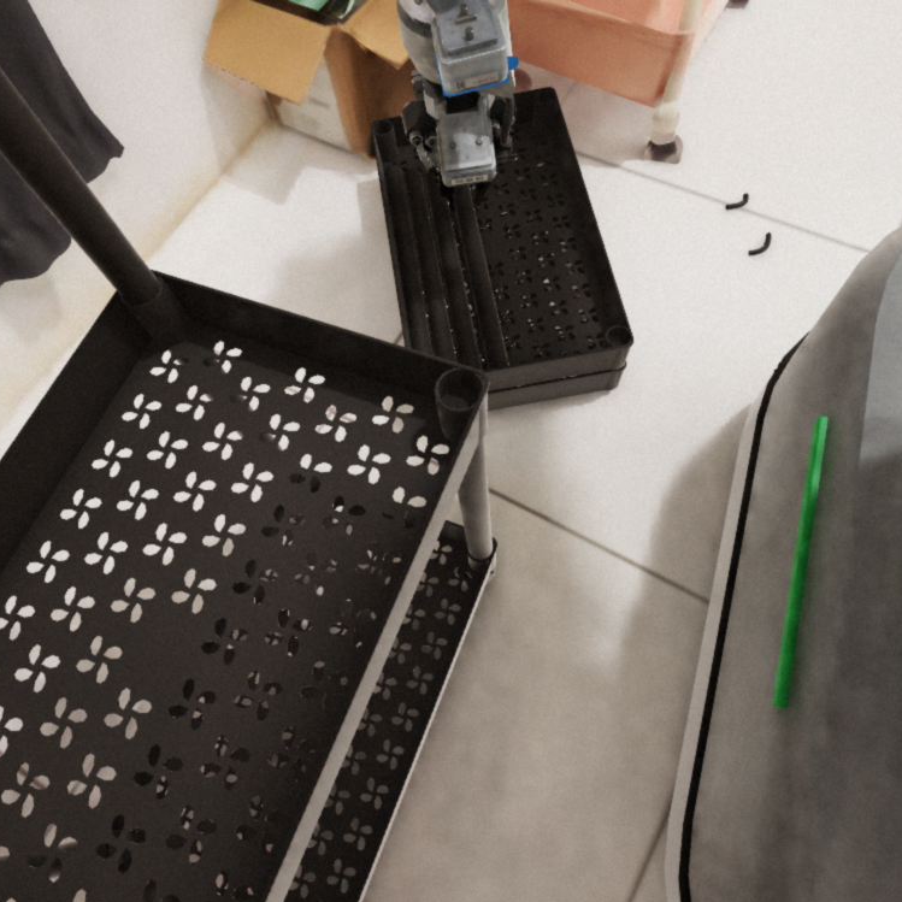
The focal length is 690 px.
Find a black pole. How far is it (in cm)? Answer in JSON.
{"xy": [19, 140], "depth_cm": 24.8}
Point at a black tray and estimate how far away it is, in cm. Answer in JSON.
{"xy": [538, 107], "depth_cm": 70.7}
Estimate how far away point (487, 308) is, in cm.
62.8
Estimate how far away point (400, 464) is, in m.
0.327
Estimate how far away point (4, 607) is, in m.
0.319
